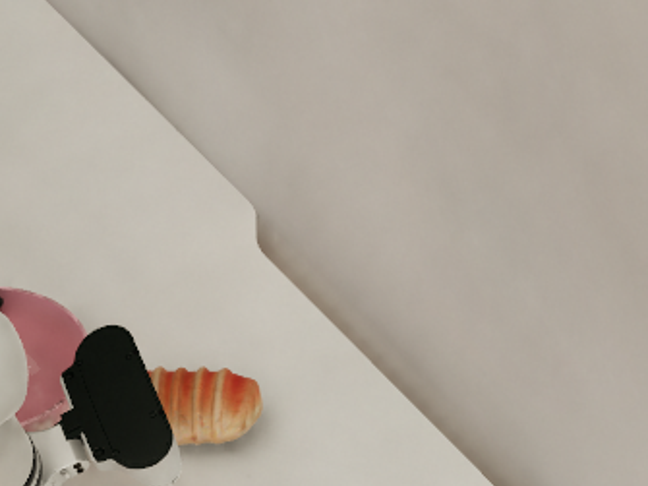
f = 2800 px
Which of the two, the spot at (x=252, y=428) or the spot at (x=569, y=86), is further from the camera? -> spot at (x=252, y=428)
What's the distance to the spot at (x=412, y=423) from the camera position in feet? No need to be exact. -> 6
What is the depth value of the spot at (x=300, y=477) in feet? No need to be exact. -> 6
Looking at this photo, what's the depth of the spot at (x=529, y=86) in feet? No need to be exact. -> 6
I'd like the distance from the camera to the spot at (x=207, y=237). In feet, please. No need to be exact. -> 7
what is distance of the spot at (x=428, y=22) to the camera
In feet, please. No need to be exact. -> 6
Roughly how far is the spot at (x=207, y=237) from the spot at (x=300, y=477) in the actual scene in feet? No need to be exact. -> 1
